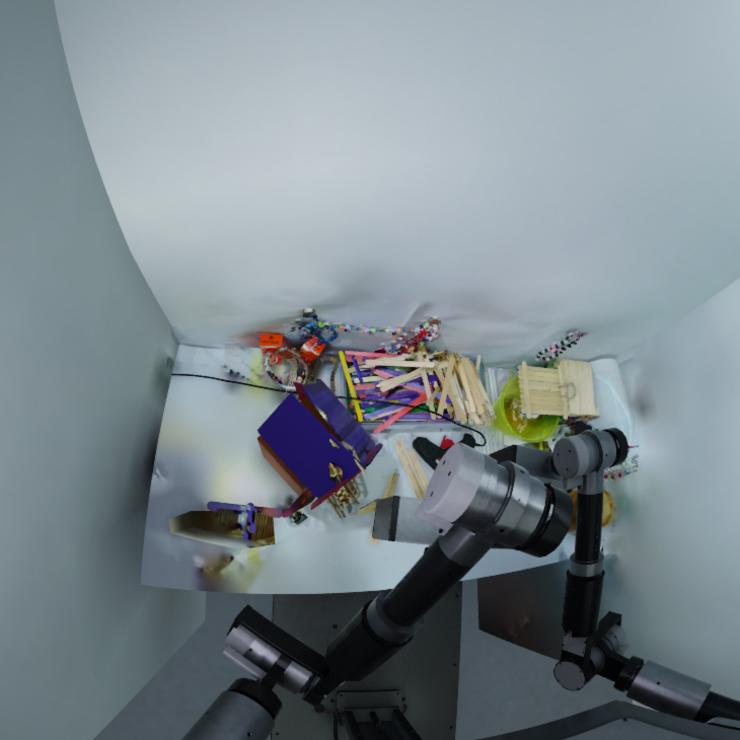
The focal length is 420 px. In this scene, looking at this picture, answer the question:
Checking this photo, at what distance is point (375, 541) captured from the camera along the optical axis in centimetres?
72.5

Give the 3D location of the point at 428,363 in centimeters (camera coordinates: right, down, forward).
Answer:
(10.9, -1.2, 77.6)

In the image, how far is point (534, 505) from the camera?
0.785 ft

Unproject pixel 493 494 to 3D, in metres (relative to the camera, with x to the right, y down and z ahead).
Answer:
(0.074, 0.076, 0.240)

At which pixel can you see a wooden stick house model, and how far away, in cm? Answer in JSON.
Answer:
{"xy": [572, 397], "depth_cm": 80.9}

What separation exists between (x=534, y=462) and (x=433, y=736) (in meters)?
0.92

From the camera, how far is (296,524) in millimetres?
708

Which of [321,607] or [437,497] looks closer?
[437,497]

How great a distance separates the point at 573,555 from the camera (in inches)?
18.81

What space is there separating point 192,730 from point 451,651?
896 mm

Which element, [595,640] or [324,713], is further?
[324,713]

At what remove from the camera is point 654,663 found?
0.40 metres

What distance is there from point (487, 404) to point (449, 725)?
3.065ft

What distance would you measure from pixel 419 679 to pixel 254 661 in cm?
76.8

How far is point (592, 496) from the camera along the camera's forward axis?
17.63 inches

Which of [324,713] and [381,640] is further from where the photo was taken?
[324,713]

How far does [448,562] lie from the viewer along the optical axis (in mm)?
269

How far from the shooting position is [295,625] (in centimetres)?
91.7
